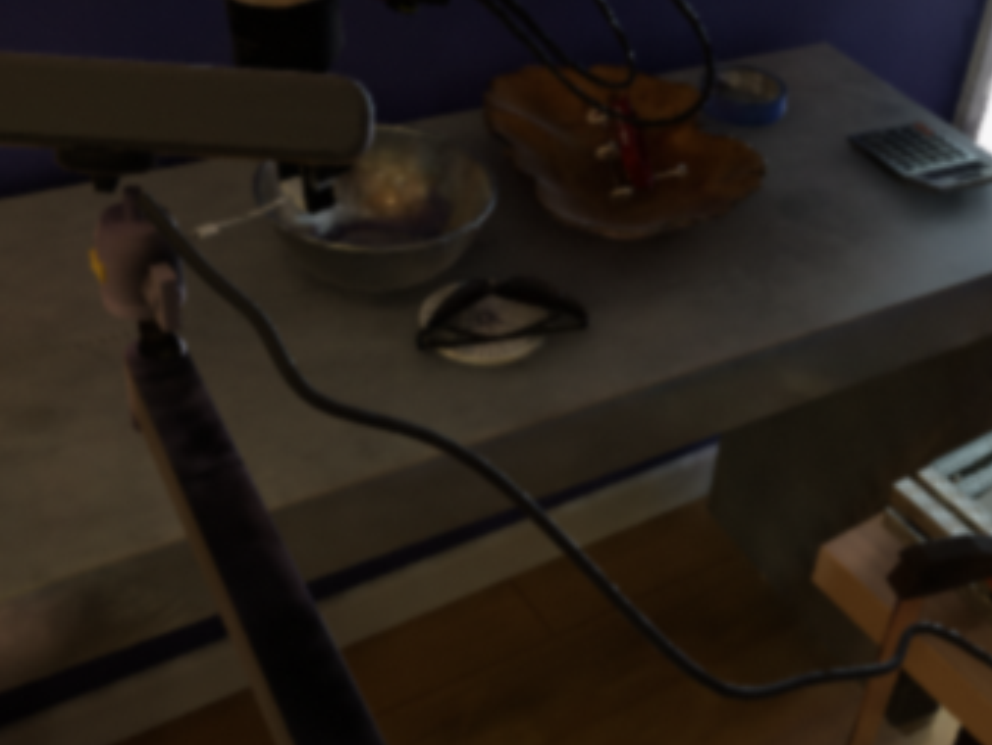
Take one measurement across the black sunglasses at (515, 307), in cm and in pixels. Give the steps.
True size ≈ 11.2 cm
Endpoints: (430, 319), (570, 300)
Apparent size = √((570 - 430)² + (319 - 300)²) = 141 px
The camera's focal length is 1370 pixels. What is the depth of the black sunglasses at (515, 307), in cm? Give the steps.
Distance from the camera = focal length · true size / apparent size = 1370 · 11.2 / 141 = 108.8 cm
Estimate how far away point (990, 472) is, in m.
0.930
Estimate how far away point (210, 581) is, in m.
0.428
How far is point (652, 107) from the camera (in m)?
1.380
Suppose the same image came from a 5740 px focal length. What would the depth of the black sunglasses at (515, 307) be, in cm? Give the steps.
Distance from the camera = focal length · true size / apparent size = 5740 · 11.2 / 141 = 455.9 cm
